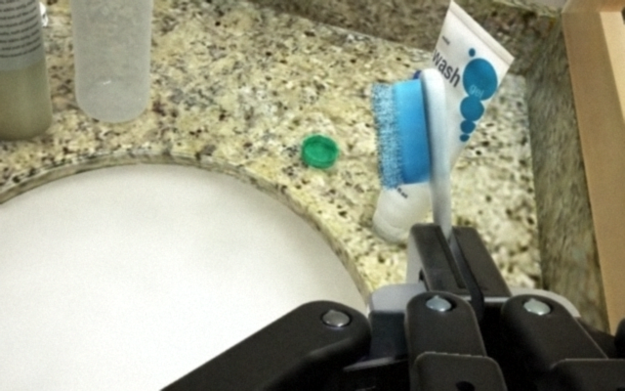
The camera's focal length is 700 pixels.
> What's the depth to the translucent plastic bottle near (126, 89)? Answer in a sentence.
The translucent plastic bottle near (126, 89) lies at roughly 54.3 centimetres from the camera.
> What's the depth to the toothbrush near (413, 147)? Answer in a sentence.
The toothbrush near (413, 147) lies at roughly 15.0 centimetres from the camera.
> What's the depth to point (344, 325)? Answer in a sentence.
Point (344, 325) lies at roughly 11.3 centimetres from the camera.
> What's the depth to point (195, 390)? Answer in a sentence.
Point (195, 390) lies at roughly 9.6 centimetres from the camera.
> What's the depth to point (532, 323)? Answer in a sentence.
Point (532, 323) lies at roughly 11.5 centimetres from the camera.
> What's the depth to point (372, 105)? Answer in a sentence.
Point (372, 105) lies at roughly 15.4 centimetres from the camera.
